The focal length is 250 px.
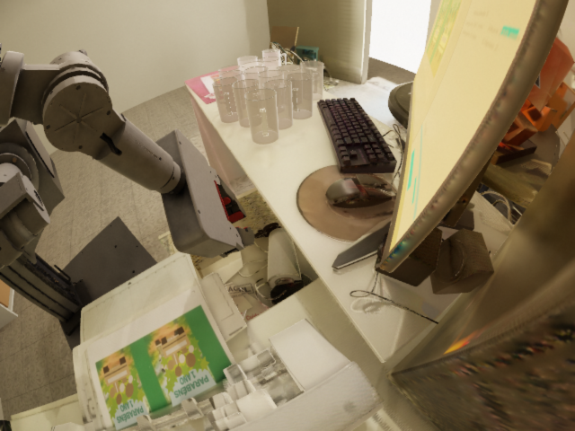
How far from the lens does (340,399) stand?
23.0 cm

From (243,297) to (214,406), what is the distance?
0.354 m

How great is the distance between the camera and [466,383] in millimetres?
153

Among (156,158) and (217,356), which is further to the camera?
(217,356)

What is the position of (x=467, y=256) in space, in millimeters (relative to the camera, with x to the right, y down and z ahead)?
(259, 59, 290)

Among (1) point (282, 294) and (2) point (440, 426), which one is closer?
(2) point (440, 426)

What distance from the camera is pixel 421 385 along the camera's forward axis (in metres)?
0.237

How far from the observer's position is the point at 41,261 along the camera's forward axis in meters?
0.556

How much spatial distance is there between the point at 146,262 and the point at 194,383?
2.077ft

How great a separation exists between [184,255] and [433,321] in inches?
19.71

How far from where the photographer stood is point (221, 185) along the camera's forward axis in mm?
462

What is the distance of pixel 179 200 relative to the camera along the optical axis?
0.285 metres

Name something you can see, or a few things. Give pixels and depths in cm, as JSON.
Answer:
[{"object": "white cutting plotter", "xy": [328, 396], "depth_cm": 23.2}, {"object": "monitor", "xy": [474, 36], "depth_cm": 11.7}, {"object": "black keyboard", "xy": [359, 143], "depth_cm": 54.9}]

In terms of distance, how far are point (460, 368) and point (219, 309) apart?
1.271 feet

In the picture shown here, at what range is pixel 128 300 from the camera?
0.441m

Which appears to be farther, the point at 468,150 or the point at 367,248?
the point at 367,248

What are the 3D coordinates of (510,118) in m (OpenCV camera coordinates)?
(0.107, -0.046, 0.079)

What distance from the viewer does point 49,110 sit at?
11.0cm
